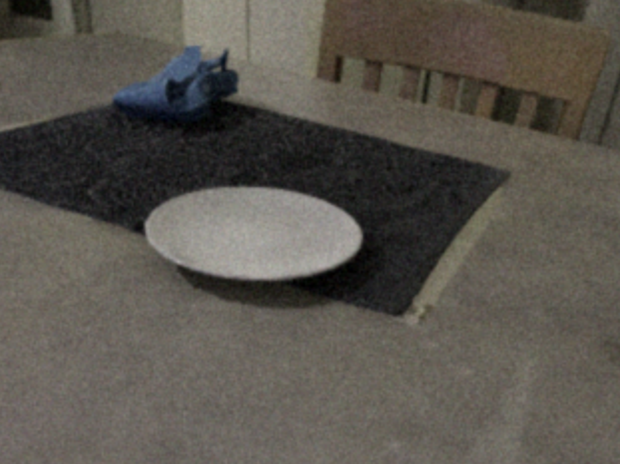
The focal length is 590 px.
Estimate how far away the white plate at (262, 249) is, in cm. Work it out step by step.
Actual size ≈ 13.8 cm
Edge pixels: (145, 233), (362, 233)
Size in the image = 362 - 145 = 217 px
Distance = focal length * actual size / size in the image = 590 * 13.8 / 217 = 37.5 cm
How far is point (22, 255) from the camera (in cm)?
35.7
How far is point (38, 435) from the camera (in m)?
0.243
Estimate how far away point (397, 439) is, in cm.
26.7
